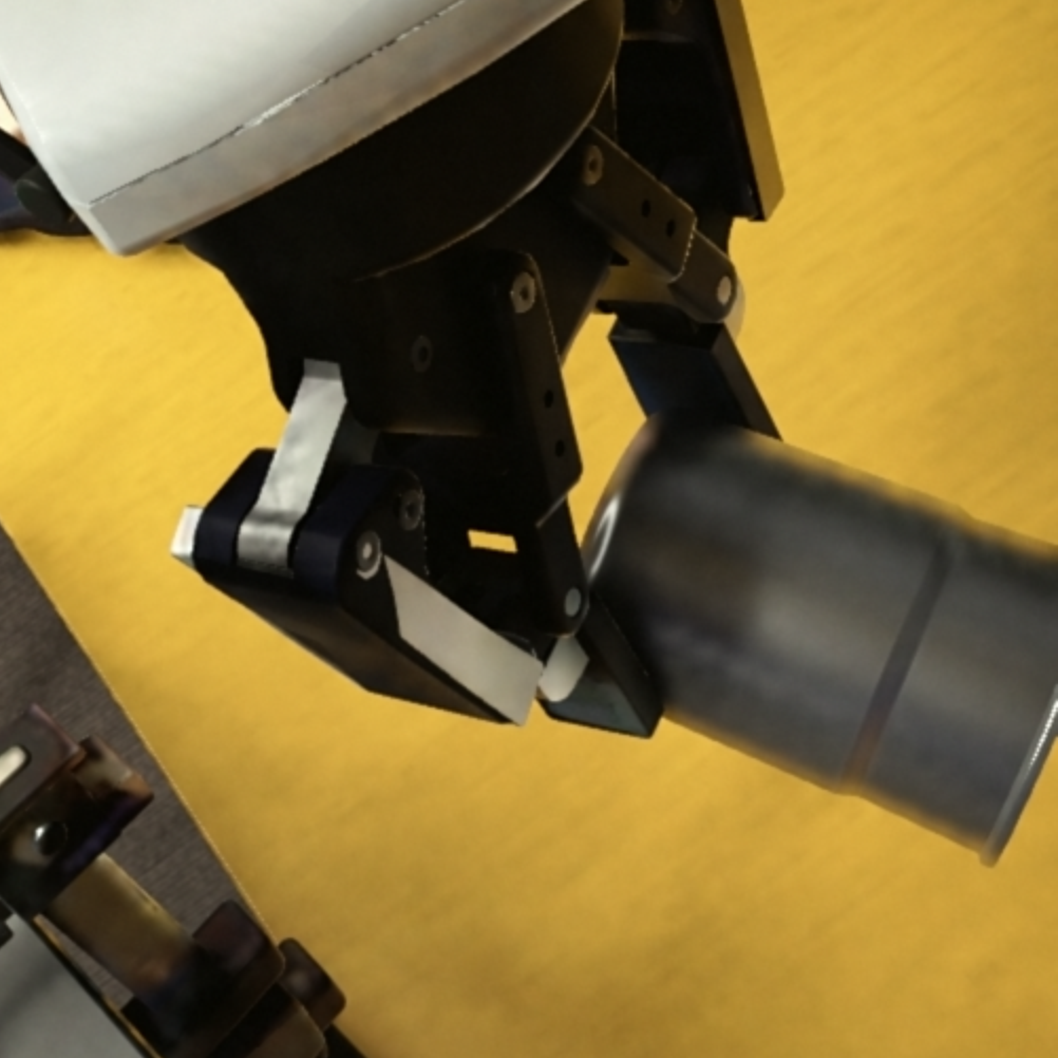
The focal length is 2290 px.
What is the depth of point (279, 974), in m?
0.484
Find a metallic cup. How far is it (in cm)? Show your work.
Position in the image: (873, 621)
Opposite edges: (762, 762), (891, 481)
Span in pixels = sqrt((891 - 762)^2 + (762 - 481)^2) = 309 px
True span: about 5.3 cm
Distance from the camera = focal length * true span / span in pixels = 2290 * 5.3 / 309 = 39.3 cm
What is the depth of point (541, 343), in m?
0.345
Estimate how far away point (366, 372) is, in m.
0.326
